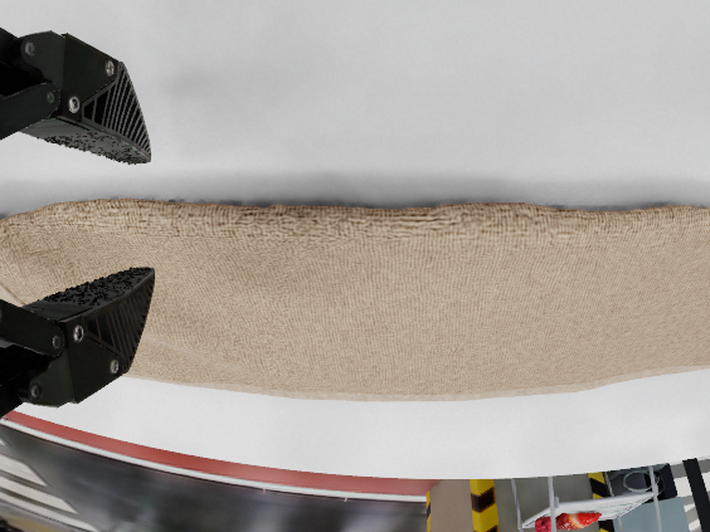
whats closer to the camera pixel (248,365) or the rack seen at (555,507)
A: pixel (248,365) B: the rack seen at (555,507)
A
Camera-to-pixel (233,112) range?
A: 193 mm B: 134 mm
A
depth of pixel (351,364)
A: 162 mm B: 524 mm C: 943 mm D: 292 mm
D
